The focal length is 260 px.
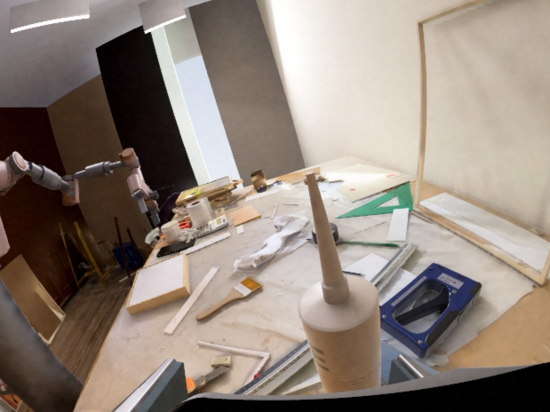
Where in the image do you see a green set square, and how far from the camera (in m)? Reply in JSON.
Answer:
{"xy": [402, 197], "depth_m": 0.768}

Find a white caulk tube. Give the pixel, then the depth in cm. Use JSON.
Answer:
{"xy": [334, 307], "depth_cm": 15.8}

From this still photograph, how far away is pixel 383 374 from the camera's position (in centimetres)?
26.4

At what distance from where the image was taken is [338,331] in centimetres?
14.4

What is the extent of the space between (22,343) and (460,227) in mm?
974

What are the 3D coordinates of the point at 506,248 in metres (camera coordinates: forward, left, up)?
(0.387, -0.474, -0.086)

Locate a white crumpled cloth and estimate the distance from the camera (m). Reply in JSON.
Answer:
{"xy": [275, 241], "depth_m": 0.719}

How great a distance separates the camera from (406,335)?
30.1 centimetres

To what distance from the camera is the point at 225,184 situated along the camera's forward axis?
1.239 metres

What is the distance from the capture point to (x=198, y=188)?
4.405 ft

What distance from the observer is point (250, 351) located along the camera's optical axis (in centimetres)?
39.1

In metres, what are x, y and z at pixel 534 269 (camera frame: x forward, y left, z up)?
(0.305, -0.480, -0.117)

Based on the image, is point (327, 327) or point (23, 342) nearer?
point (327, 327)

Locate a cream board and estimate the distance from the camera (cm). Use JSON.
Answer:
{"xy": [354, 180], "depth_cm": 103.1}

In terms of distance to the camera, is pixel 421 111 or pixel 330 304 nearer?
pixel 330 304

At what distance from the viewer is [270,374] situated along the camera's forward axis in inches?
12.87

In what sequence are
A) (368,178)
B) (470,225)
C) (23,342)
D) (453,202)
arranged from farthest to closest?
(368,178)
(453,202)
(470,225)
(23,342)

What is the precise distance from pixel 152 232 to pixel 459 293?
1086 millimetres

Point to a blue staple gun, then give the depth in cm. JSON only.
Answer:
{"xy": [452, 283], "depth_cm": 35.0}

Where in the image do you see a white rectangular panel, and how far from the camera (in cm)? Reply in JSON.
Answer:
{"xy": [169, 272], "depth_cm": 69.3}

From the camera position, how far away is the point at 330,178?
1.160 meters

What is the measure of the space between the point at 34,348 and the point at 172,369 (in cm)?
56.5

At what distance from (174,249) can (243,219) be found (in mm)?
278
